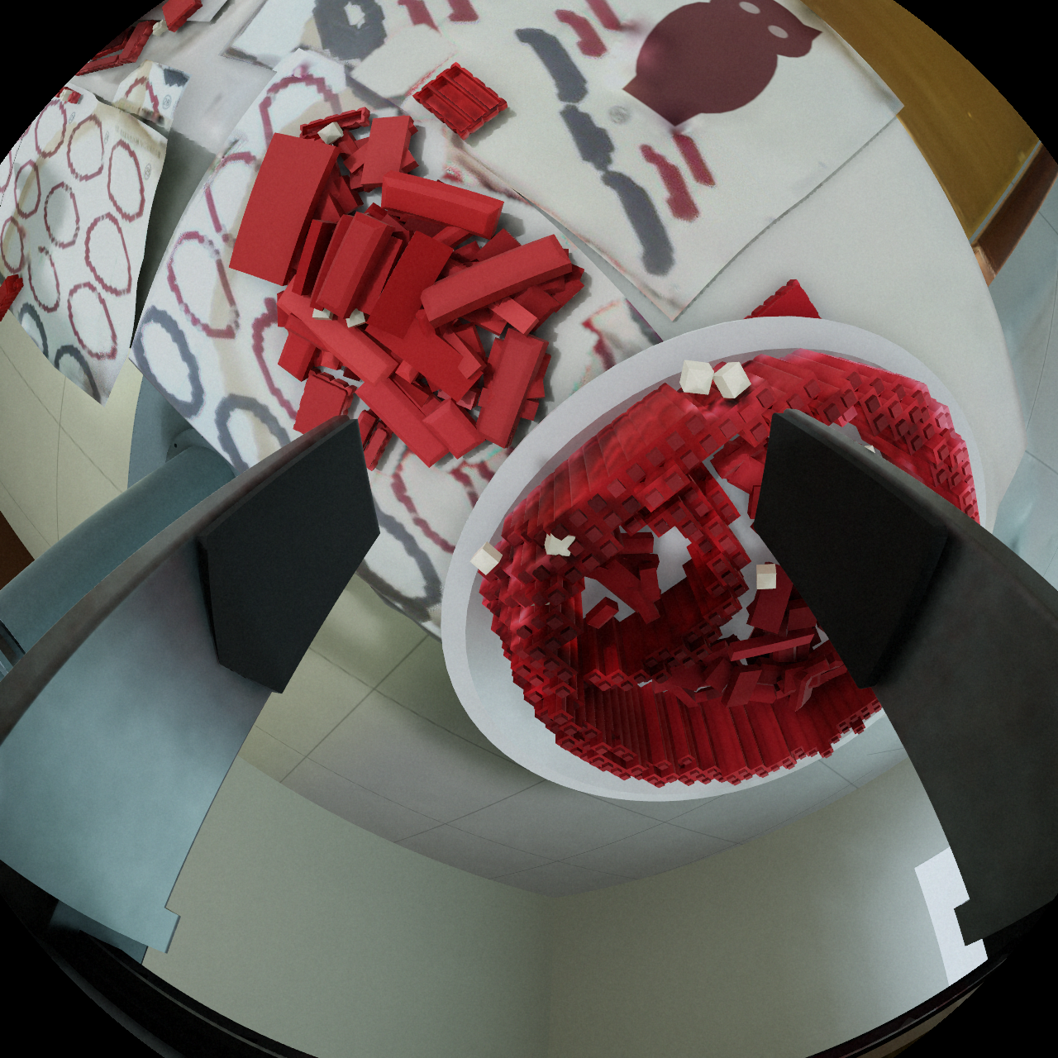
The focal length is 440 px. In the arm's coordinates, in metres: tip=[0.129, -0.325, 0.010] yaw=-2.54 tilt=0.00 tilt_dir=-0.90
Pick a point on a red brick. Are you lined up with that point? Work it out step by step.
Red brick: at (423, 415)
Spot straight below the gripper: (562, 383)
Gap right in the image ≈ -0.060 m
Gap up in the image ≈ -0.010 m
Image right, in the arm's axes = (cos(yaw), sin(yaw)) = (cos(-2.54), sin(-2.54)) = (-0.824, -0.566)
Image up, in the arm's axes = (-sin(yaw), cos(yaw)) = (0.566, -0.824)
Move = gap right * image right + gap up * image up = -0.060 * (-0.824, -0.566) + (-0.010) * (0.566, -0.824) = (0.044, 0.042) m
Target = tip + move = (0.129, -0.325) + (0.044, 0.042) = (0.173, -0.283) m
Distance to move = sqrt(0.044^2 + 0.042^2) = 0.061 m
Lined up (within 0.02 m)? 0.061 >= 0.02, so no
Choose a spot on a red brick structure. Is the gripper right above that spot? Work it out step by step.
Red brick structure: at (546, 660)
Spot straight below the gripper: (562, 383)
Gap right in the image ≈ -0.007 m
Gap up in the image ≈ -0.093 m
Image right, in the arm's axes = (cos(yaw), sin(yaw)) = (cos(-2.54), sin(-2.54)) = (-0.824, -0.566)
Image up, in the arm's axes = (-sin(yaw), cos(yaw)) = (0.566, -0.824)
Move = gap right * image right + gap up * image up = -0.007 * (-0.824, -0.566) + (-0.093) * (0.566, -0.824) = (-0.047, 0.081) m
Target = tip + move = (0.129, -0.325) + (-0.047, 0.081) = (0.082, -0.244) m
Distance to move = sqrt((-0.047)^2 + 0.081^2) = 0.094 m
Lined up (within 0.02 m)? 0.094 >= 0.02, so no
